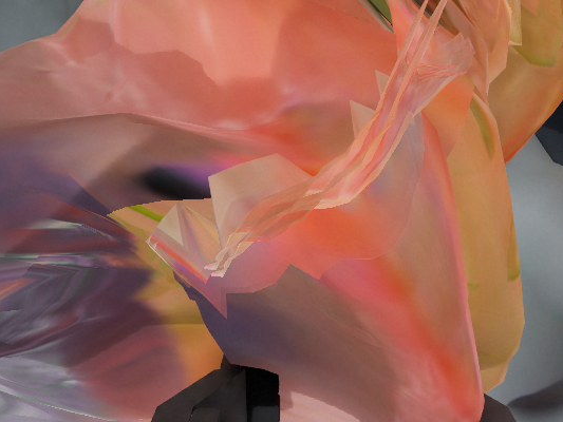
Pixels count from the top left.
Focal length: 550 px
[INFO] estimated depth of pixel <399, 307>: 9.3 cm
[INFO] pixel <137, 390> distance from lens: 15.9 cm
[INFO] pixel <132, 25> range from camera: 14.9 cm
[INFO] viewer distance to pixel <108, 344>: 15.0 cm
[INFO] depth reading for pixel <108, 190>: 12.4 cm
